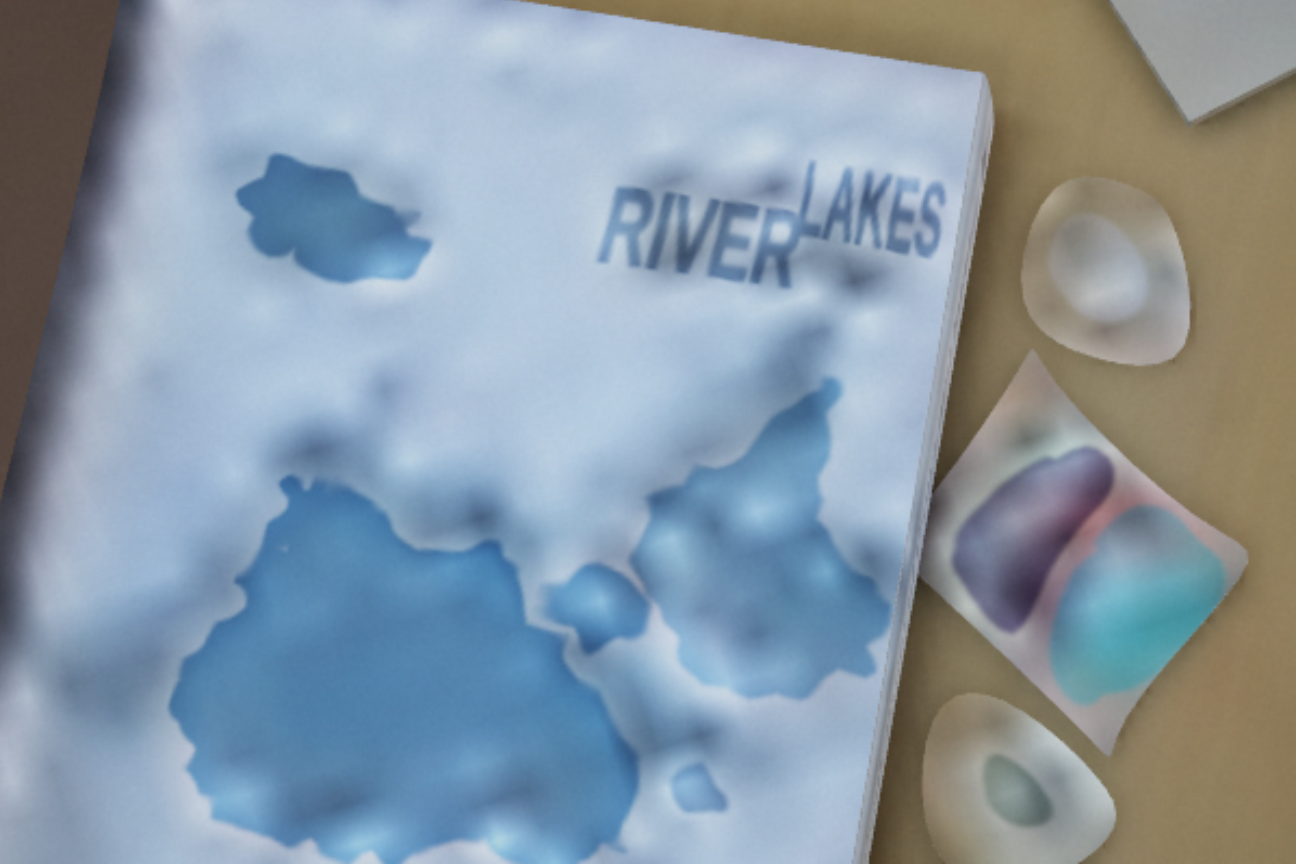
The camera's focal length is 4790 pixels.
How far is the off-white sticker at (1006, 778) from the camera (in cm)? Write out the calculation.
Real size ~ 3.9 cm
Edges: (923, 778), (1096, 778)
Apparent size = 1096 - 923 = 173 px
Distance from the camera = focal length * real size / apparent size = 4790 * 3.9 / 173 = 108.0 cm
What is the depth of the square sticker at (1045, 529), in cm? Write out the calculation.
Real size ~ 6.9 cm
Edges: (964, 452), (1176, 653)
Apparent size = sqrt((1176 - 964)**2 + (653 - 452)**2) = 292 px
Distance from the camera = focal length * real size / apparent size = 4790 * 6.9 / 292 = 113.2 cm
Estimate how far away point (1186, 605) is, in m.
1.107
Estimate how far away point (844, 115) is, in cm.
112.4
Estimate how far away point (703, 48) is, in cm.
113.1
